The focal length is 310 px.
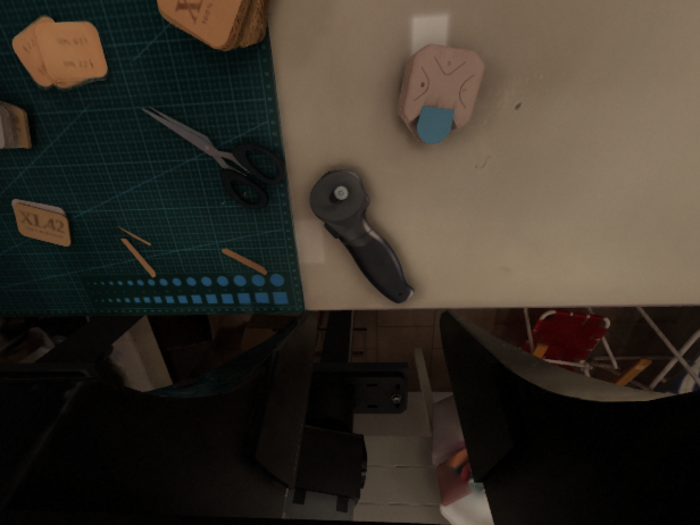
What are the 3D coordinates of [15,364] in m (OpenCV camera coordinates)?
(-0.501, 0.152, 0.459)

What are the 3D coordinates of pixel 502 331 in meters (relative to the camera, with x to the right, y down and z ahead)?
(0.808, 0.364, 1.640)

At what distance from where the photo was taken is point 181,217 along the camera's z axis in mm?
344

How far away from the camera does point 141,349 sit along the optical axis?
3.934 ft

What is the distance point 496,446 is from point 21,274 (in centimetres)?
54.7

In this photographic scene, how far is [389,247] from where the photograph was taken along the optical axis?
1.096ft

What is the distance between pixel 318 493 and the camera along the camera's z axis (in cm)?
28.0

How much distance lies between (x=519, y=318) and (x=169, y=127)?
5.666 feet

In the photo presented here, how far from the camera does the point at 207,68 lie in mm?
281

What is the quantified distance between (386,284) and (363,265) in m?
0.035

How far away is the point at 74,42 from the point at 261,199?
0.679ft

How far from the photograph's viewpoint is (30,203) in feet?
1.127

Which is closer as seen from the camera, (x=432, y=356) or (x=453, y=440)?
(x=453, y=440)

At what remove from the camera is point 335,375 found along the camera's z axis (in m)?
0.415

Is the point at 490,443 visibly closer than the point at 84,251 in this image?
Yes

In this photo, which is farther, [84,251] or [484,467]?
[84,251]

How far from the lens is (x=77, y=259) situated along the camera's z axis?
1.225 ft

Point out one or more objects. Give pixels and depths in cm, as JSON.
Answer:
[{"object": "grey rotary cutter", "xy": [330, 200], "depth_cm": 31.1}, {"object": "red folding chair", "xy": [563, 332], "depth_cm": 138.2}, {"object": "card tag", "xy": [80, 42], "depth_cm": 27.4}]
